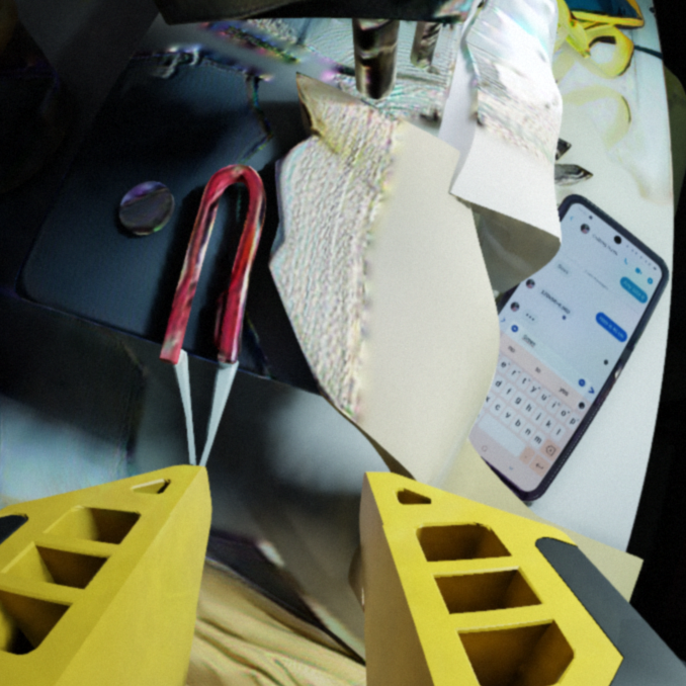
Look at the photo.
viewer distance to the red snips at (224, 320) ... 154 mm.
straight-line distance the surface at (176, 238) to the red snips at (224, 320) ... 41 mm.
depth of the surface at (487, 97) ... 171 mm.
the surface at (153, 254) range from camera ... 172 mm.
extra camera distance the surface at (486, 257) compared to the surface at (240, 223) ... 61 mm.
